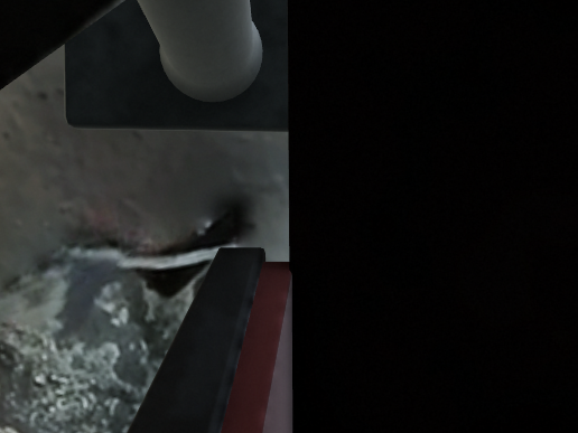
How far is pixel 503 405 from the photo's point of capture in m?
0.090

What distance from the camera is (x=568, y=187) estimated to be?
90mm

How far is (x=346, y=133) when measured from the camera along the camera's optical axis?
0.306 feet

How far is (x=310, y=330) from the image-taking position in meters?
0.094

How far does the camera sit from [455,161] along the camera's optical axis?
0.092m

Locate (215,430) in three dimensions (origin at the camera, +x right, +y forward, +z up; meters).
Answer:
(-0.005, 0.070, -0.016)

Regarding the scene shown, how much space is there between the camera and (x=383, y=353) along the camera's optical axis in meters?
0.092

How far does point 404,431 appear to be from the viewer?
92mm

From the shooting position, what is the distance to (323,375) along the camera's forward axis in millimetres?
93
